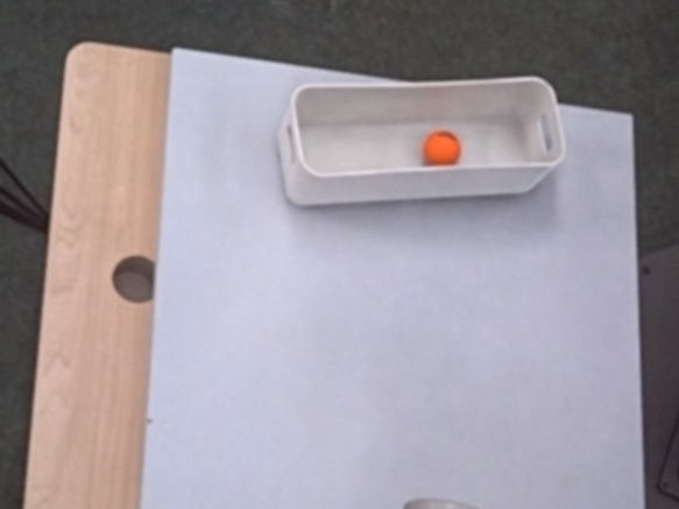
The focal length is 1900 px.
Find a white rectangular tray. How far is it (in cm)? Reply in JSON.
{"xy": [376, 129], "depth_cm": 196.8}
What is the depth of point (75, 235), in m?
1.860
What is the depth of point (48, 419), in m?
1.787
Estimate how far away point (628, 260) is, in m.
2.012
